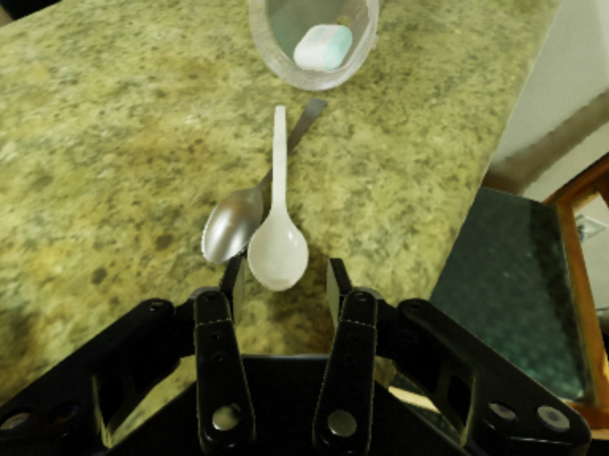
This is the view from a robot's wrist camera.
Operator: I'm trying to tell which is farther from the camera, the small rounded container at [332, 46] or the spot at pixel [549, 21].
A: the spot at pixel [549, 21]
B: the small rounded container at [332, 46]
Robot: A
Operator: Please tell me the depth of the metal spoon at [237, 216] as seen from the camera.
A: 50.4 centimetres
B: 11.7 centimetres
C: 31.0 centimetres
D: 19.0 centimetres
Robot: D
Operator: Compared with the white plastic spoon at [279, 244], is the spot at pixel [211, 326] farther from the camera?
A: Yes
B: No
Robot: B
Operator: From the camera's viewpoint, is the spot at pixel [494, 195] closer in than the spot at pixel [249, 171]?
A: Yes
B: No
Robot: B
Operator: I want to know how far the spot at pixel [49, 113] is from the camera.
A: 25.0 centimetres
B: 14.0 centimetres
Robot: A
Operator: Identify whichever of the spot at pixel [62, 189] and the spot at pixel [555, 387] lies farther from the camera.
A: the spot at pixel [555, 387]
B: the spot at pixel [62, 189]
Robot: A
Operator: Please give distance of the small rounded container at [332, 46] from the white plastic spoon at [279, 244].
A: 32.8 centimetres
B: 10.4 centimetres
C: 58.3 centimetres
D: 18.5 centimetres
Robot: D
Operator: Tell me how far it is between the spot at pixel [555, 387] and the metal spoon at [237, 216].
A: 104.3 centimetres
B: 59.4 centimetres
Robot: B
